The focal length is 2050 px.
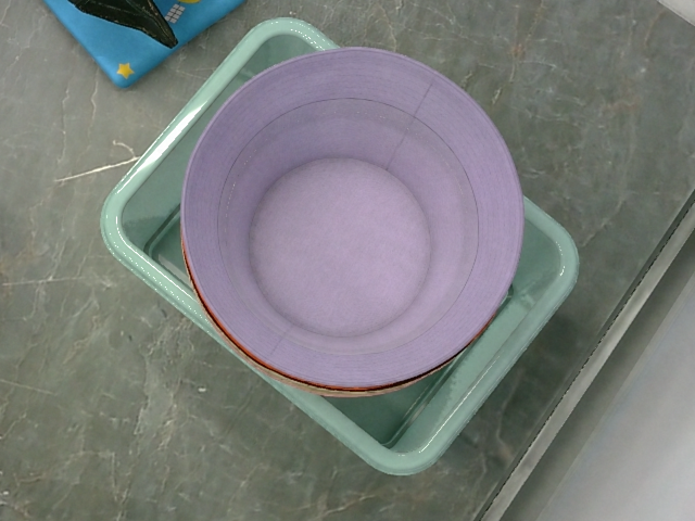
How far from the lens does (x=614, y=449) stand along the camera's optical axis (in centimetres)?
150.1

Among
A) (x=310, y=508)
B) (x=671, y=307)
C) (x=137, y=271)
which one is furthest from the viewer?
(x=671, y=307)

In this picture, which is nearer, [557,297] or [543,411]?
[557,297]

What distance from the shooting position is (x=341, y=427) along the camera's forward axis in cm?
143.5

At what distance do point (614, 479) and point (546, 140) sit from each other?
13.30 inches

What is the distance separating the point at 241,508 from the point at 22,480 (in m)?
0.168

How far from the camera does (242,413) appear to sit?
1581mm

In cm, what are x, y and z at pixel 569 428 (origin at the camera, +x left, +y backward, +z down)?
(-18.2, -167.8, 13.7)

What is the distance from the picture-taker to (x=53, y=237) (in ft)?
5.228

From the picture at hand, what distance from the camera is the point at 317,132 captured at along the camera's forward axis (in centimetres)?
146.1

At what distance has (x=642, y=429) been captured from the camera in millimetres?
1435

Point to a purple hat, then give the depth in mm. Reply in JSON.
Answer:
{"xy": [345, 241], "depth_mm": 1492}

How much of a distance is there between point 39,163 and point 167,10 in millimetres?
157

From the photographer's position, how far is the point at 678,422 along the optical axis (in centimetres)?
130.7

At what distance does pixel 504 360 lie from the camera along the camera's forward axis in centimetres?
145.4

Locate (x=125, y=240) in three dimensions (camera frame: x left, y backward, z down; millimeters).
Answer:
(157, -1446, -14)

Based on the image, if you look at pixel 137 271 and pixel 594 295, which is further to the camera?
pixel 594 295

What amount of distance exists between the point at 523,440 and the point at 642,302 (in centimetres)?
15.3
